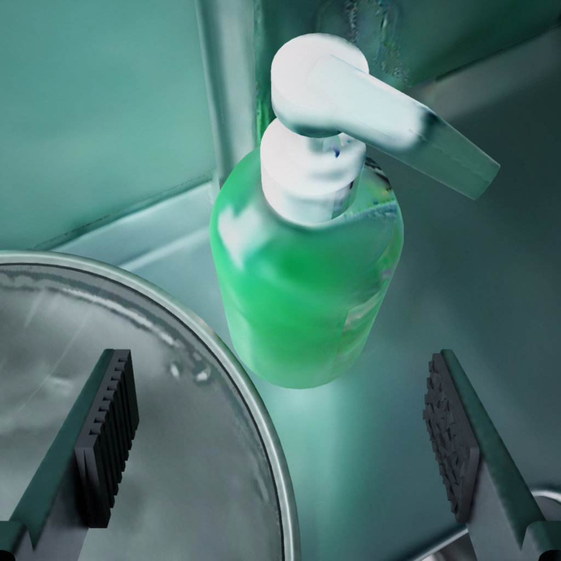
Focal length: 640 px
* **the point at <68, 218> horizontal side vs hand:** left
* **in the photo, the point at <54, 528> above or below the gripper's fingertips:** below
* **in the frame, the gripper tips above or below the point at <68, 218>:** below
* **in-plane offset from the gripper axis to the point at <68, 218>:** left by 10.4 cm, down by 1.0 cm
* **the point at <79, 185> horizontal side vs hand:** left
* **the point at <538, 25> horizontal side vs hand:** right
